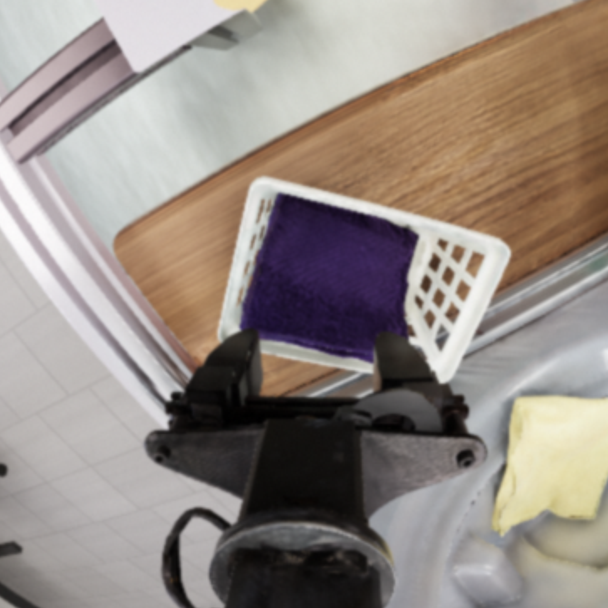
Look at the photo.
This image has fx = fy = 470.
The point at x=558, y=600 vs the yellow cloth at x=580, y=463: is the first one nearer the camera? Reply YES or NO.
YES
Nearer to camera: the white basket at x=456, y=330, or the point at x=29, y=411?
white basket at x=456, y=330
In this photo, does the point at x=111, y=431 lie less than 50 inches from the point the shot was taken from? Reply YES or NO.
NO
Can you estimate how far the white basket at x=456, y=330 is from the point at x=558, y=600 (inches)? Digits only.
7.7
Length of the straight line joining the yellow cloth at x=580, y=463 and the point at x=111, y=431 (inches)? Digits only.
63.3
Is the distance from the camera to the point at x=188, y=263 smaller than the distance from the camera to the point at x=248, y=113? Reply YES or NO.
YES
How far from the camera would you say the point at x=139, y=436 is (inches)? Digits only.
62.0
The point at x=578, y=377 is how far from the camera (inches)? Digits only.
10.4
